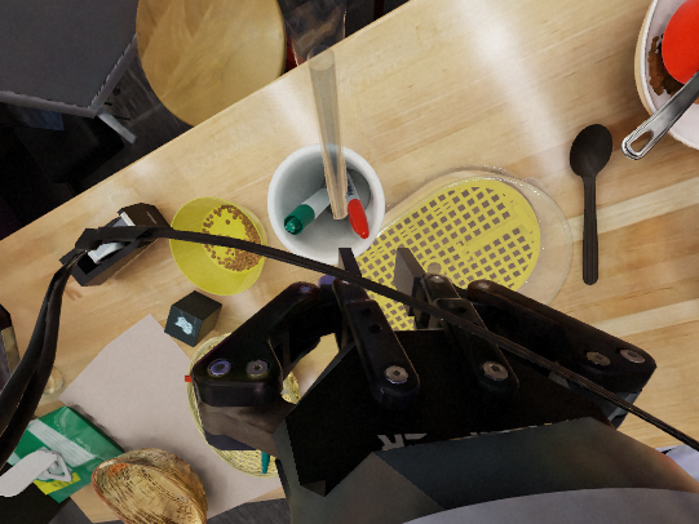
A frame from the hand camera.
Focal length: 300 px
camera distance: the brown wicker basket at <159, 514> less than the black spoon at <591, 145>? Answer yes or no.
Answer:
No.
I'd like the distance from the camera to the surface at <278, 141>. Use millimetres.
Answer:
~347 millimetres.
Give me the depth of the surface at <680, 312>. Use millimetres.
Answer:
~354 millimetres.
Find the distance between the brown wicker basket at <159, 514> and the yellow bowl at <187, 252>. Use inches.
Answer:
~22.1 inches.
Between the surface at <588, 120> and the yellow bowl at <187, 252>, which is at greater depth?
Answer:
The yellow bowl at <187, 252>.
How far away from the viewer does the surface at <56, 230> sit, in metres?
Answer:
~0.420 metres.
